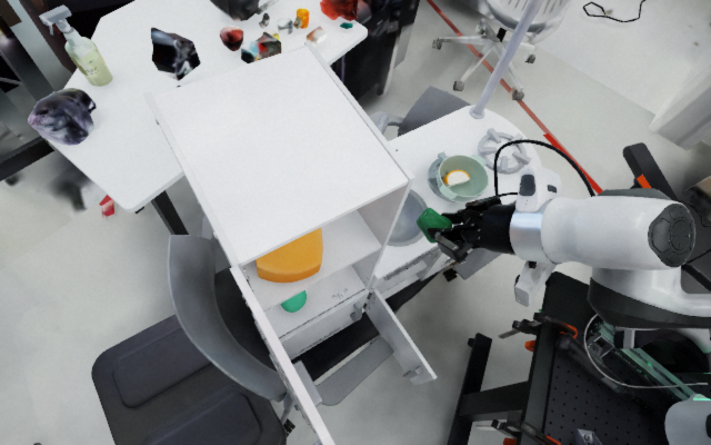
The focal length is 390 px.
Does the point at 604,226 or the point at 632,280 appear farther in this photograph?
the point at 632,280

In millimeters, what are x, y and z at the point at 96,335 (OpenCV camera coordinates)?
(-1025, 446, 1550)

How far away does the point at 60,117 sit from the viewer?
3.762 ft

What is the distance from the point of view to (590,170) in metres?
2.229

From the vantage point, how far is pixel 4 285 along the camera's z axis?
159.7 cm

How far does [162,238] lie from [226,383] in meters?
0.807

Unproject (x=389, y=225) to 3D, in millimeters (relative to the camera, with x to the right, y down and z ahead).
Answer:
(55, 5, 640)

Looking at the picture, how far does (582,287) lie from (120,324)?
165.7 centimetres

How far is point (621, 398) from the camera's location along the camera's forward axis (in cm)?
91.2

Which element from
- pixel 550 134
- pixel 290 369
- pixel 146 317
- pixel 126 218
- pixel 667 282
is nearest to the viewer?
pixel 290 369

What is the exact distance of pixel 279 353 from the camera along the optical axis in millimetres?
361

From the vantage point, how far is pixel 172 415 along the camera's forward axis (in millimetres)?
1203

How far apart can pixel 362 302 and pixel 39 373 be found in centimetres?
134.5

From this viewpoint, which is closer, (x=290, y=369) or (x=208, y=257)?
(x=290, y=369)

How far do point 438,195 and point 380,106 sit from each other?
145.0cm

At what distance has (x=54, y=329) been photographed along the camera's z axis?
1543 mm

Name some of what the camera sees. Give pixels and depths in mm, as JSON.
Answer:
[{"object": "light green pan", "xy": [473, 164], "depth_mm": 936}, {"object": "green vegetable", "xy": [424, 218], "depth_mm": 693}, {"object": "spray bottle", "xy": [86, 62], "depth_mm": 1228}, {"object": "cabinet door", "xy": [309, 402], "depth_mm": 348}]

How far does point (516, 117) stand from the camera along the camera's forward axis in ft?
7.728
